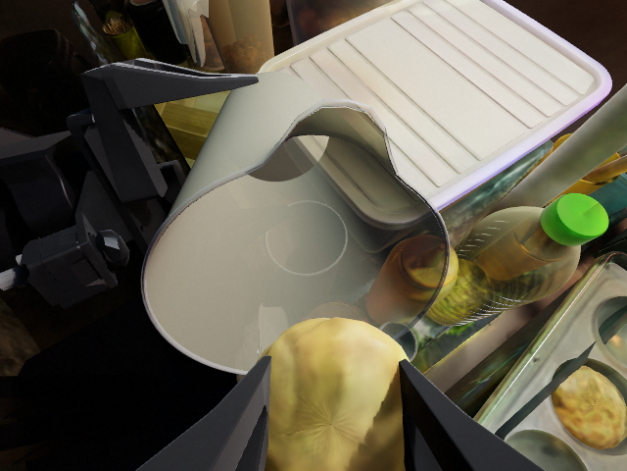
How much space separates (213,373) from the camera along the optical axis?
0.989 m

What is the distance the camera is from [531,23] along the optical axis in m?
0.419

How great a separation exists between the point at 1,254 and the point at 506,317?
496 mm

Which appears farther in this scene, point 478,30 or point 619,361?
point 478,30

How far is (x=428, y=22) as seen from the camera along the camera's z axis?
43.5 cm

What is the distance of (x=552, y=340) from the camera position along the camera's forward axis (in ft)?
0.822

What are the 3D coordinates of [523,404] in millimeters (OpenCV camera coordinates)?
(158, 127, 233)

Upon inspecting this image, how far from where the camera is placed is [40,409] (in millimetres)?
710

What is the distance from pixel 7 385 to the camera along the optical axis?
60.4 centimetres

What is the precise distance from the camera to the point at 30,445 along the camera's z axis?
59.0 cm

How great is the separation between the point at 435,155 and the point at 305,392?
1.041 ft

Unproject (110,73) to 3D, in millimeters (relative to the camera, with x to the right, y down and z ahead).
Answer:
(-98, -78, 149)

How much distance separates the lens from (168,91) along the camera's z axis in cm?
16.4

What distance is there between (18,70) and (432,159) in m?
1.865

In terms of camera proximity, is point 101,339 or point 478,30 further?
point 101,339

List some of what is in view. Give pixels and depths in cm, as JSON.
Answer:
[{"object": "round snack", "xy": [588, 391], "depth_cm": 23.1}]

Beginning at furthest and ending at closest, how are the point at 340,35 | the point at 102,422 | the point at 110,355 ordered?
the point at 110,355
the point at 102,422
the point at 340,35

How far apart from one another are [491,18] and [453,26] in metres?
0.057
